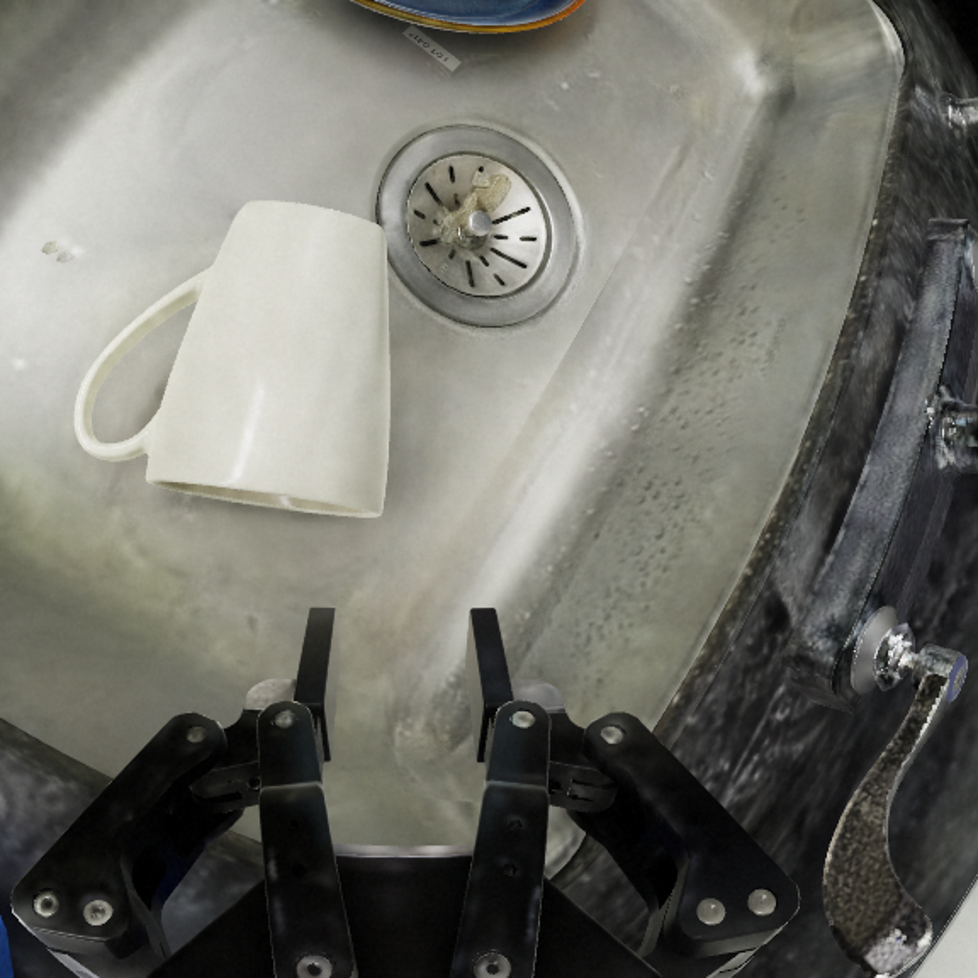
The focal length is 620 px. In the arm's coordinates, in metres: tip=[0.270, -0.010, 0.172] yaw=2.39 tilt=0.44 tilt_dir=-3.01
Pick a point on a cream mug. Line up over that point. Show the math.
Cream mug: pixel (303, 340)
Going straight down, the gripper lands at: (322, 542)
Error right in the image ≈ -0.020 m
Error up in the image ≈ 0.084 m
Image right, in the arm's axes = (cos(yaw), sin(yaw)) = (cos(2.39), sin(2.39)) = (-0.731, 0.683)
Image up, in the arm's axes = (-sin(yaw), cos(yaw)) = (-0.683, -0.731)
Move = error right × image right + error up × image up = -0.020 × (-0.731, 0.683) + 0.084 × (-0.683, -0.731) = (-0.043, -0.075) m
New position = tip + move = (0.270, -0.010) + (-0.043, -0.075) = (0.227, -0.085) m
Distance to move = √((-0.043)² + (-0.075)²) = 0.086 m
Lined up before moving (within 0.02 m)? 0.086 ≥ 0.02, so no
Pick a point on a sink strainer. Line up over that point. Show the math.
Sink strainer: pixel (479, 216)
Going straight down, the gripper lands at: (322, 542)
Error right in the image ≈ 0.086 m
Error up in the image ≈ 0.169 m
Image right, in the arm's axes = (cos(yaw), sin(yaw)) = (cos(2.39), sin(2.39)) = (-0.731, 0.683)
Image up, in the arm's axes = (-sin(yaw), cos(yaw)) = (-0.683, -0.731)
Move = error right × image right + error up × image up = 0.086 × (-0.731, 0.683) + 0.169 × (-0.683, -0.731) = (-0.178, -0.065) m
New position = tip + move = (0.270, -0.010) + (-0.178, -0.065) = (0.092, -0.075) m
Distance to move = √((-0.178)² + (-0.065)²) = 0.189 m
Lined up before moving (within 0.02 m)? 0.189 ≥ 0.02, so no
